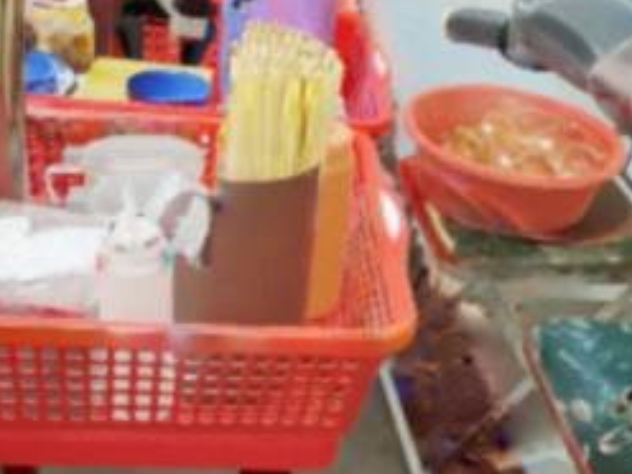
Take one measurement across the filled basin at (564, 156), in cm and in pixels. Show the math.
True size ~ 31.9 cm
Edge pixels: (415, 158), (626, 158)
Size in pixels = 626 - 415 = 211 px
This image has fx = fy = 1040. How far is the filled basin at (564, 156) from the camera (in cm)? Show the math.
Distance from the camera = focal length * true size / size in pixels = 1040 * 31.9 / 211 = 157.2 cm
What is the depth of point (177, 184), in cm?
72.8
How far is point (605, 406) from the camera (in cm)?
121.4
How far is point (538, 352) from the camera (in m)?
1.299
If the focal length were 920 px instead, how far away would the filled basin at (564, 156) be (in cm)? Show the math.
Distance from the camera = focal length * true size / size in pixels = 920 * 31.9 / 211 = 139.1 cm
